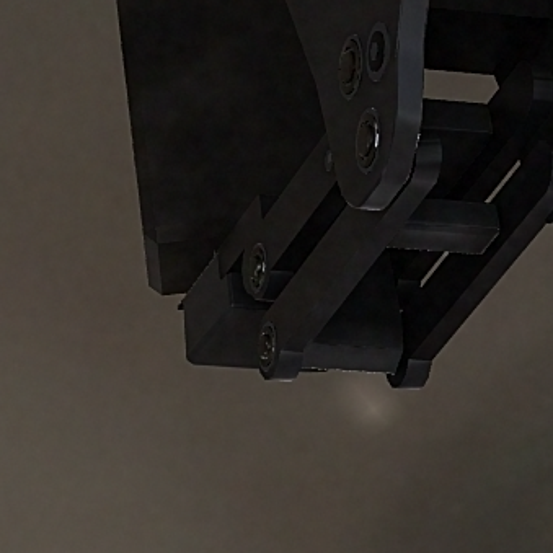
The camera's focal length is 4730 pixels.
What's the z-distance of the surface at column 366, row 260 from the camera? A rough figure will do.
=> 0.50 metres
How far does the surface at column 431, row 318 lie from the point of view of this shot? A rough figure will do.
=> 0.52 metres
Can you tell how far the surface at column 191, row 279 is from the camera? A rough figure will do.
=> 0.56 metres
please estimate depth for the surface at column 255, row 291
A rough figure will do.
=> 0.53 metres
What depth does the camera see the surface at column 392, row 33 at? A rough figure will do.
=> 0.48 metres
